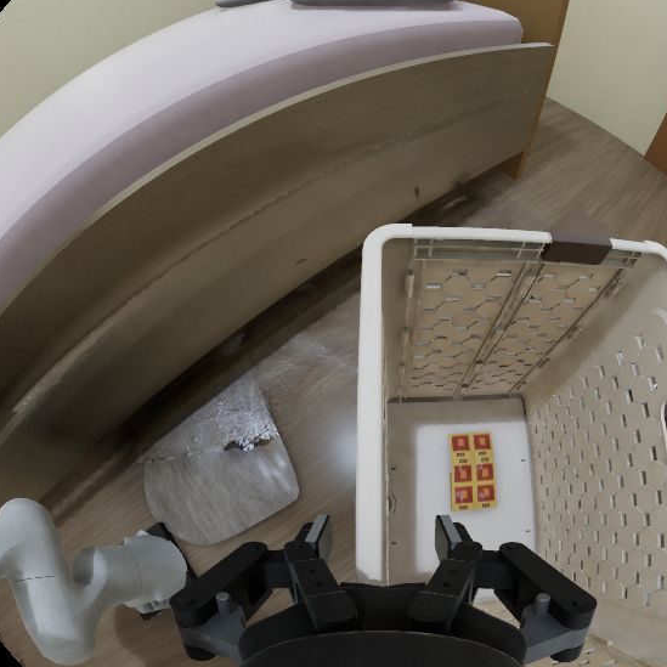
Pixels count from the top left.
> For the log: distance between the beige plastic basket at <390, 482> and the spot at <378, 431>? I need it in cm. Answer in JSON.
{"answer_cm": 43.4}
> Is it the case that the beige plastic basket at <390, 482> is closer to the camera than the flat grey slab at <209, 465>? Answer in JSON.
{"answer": true}
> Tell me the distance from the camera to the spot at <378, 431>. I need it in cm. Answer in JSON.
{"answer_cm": 17.8}
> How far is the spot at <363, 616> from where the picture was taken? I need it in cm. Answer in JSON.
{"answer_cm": 8.1}
